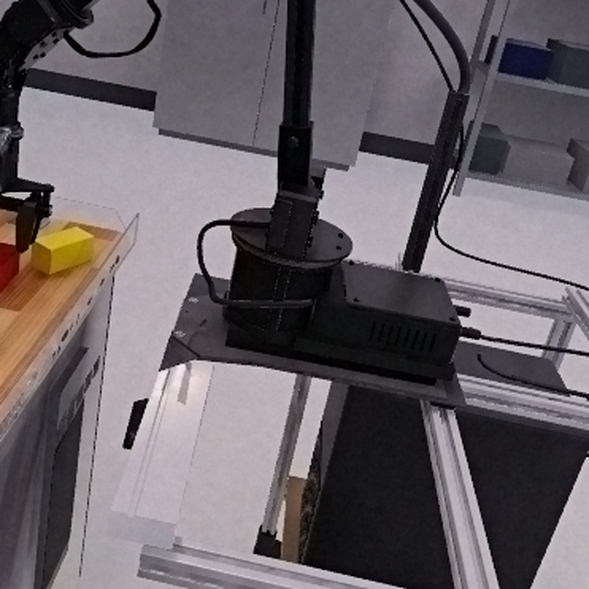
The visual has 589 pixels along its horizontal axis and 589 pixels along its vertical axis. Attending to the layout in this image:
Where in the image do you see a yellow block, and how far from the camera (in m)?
(45, 248), 0.699 m

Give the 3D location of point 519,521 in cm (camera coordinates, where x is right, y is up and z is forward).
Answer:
(23.7, -23.9, 83.1)

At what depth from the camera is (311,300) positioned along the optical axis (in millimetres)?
596

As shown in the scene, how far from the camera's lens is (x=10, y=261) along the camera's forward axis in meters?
0.67

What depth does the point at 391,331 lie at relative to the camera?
60.9 cm

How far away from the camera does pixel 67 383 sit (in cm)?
70.0

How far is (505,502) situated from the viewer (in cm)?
82.1

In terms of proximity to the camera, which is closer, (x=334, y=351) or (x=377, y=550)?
(x=334, y=351)

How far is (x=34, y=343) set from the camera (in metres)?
0.60

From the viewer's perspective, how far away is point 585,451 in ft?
2.58

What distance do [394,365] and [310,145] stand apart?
193 mm

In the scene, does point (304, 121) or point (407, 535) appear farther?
point (407, 535)

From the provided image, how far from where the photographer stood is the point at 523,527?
32.83 inches

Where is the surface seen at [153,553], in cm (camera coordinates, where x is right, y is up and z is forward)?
(-8.7, -15.6, 45.7)

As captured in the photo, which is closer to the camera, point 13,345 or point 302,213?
point 302,213

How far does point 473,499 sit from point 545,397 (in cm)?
23.2

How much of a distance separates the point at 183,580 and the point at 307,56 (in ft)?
1.22

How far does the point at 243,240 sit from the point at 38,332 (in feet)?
0.64
